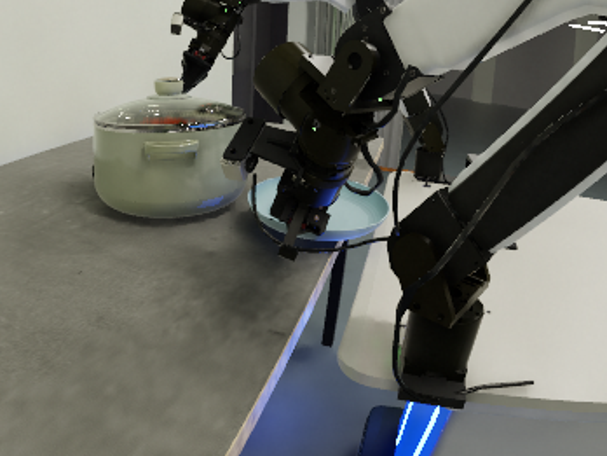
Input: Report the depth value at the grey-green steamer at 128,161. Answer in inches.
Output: 21.0
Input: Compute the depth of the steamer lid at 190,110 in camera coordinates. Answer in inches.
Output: 22.0
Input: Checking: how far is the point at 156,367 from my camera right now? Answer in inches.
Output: 12.6
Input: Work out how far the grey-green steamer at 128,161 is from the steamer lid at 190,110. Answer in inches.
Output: 4.3
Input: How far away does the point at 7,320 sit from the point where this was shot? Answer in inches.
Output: 13.3
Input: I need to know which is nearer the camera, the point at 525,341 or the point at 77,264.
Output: point at 525,341
